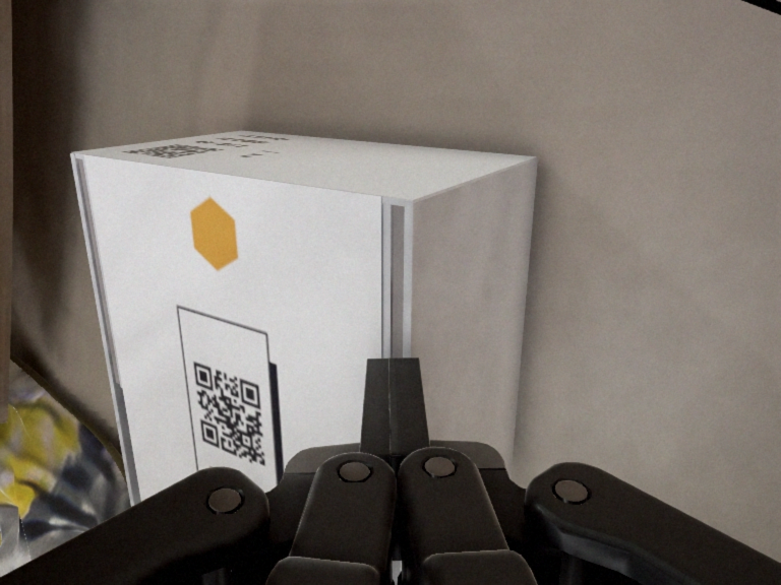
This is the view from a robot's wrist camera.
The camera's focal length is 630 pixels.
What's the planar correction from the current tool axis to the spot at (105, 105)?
Left: 13.5 cm and up: 5.0 cm

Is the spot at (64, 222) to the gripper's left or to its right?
Left

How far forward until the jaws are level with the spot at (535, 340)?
Approximately 6.9 cm

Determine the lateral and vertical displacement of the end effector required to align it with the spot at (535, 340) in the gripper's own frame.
Right: 4.7 cm and down: 1.8 cm

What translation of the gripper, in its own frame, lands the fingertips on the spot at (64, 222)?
Left: 18.0 cm, down: 1.4 cm and forward: 21.6 cm

